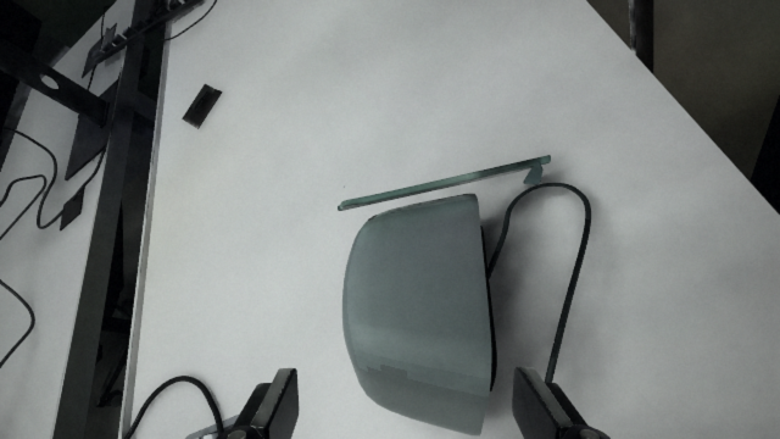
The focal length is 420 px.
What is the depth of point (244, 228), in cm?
55.1
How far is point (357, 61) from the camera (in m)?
0.561
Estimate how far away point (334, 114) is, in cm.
54.4
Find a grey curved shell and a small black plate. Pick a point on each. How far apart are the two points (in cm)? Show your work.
Grey curved shell: at (399, 277), depth: about 26.8 cm
Small black plate: at (199, 116), depth: about 73.4 cm
Difference across the image: about 40.6 cm
Depth difference = 73.4 - 26.8 = 46.6 cm
Straight-line distance = sqrt(difference across the image^2 + depth difference^2) = sqrt(40.6^2 + 46.6^2) = 61.8 cm
